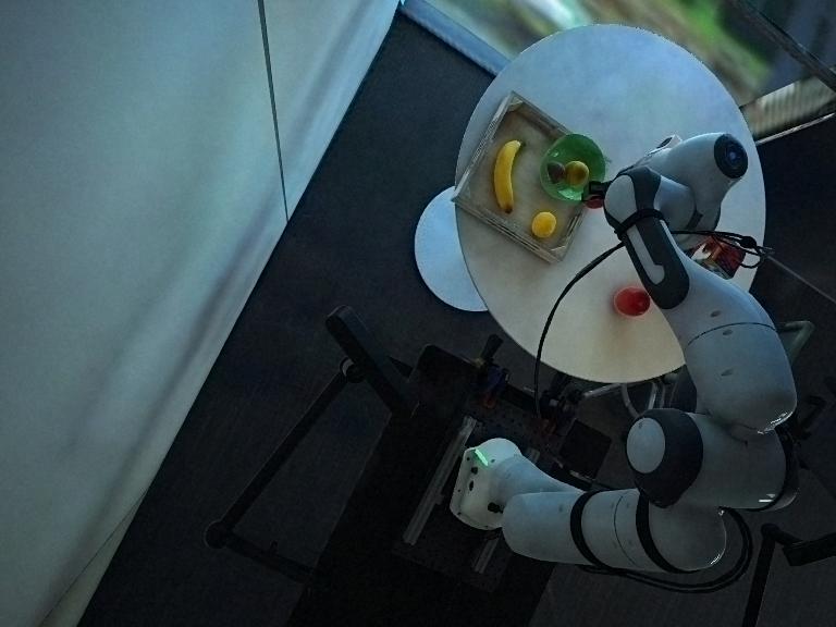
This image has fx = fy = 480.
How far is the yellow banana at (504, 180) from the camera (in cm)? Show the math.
True span ≈ 14.9 cm
Endpoints: (500, 204), (513, 141)
Apparent span = sqrt((513 - 500)^2 + (204 - 141)^2) = 64 px
Depth = focal length * true span / apparent span = 480 * 14.9 / 64 = 111.8 cm
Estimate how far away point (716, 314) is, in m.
0.618
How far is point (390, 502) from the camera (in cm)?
118.1
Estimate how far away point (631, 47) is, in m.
1.236
